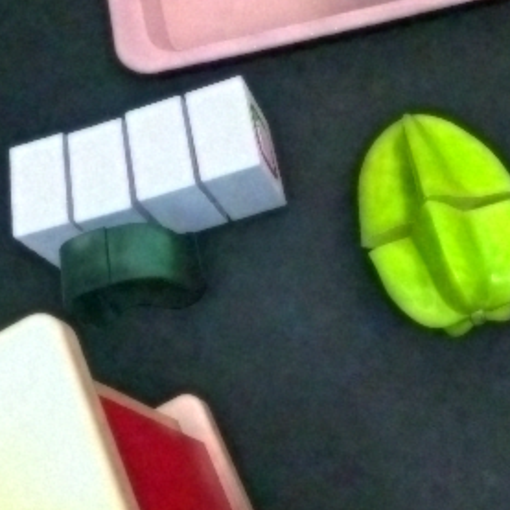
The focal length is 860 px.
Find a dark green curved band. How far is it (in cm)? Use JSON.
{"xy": [126, 271], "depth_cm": 28.0}
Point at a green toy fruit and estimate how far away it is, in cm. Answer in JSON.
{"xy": [450, 243], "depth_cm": 24.6}
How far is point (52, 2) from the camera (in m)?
0.384
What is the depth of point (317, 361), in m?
0.290
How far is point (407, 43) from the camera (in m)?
0.330
